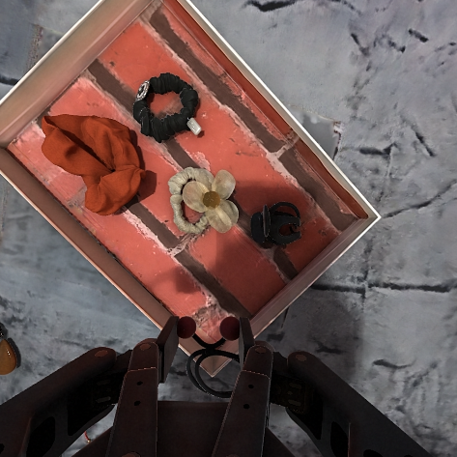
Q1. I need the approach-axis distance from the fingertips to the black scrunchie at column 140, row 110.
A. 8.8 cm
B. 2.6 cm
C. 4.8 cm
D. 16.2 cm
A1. A.

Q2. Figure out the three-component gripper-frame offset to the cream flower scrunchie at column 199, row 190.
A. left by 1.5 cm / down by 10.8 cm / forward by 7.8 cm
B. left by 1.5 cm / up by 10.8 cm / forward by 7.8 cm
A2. B.

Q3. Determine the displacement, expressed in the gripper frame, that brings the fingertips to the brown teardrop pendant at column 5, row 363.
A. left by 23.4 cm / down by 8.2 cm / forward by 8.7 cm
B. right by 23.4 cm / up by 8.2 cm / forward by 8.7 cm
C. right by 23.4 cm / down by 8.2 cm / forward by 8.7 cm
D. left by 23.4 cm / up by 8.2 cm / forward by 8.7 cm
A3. A.

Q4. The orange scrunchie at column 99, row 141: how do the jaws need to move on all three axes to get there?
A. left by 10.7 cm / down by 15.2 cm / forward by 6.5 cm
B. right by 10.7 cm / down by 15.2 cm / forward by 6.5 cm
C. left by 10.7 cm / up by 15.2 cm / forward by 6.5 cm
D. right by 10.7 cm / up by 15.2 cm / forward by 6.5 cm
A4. C.

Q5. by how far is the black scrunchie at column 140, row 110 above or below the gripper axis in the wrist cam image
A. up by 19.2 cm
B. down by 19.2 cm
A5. A.

